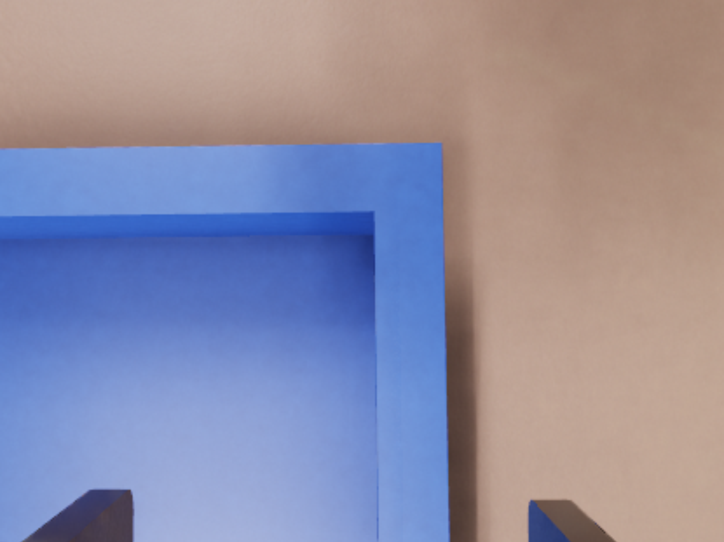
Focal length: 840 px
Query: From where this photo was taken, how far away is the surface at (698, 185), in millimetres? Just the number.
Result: 338
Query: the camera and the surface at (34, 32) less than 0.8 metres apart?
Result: yes
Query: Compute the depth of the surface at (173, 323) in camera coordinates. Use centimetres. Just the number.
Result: 33.3
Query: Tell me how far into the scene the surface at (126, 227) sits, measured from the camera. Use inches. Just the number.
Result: 11.8
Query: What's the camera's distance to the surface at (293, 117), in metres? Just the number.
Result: 0.342
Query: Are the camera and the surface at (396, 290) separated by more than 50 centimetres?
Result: no
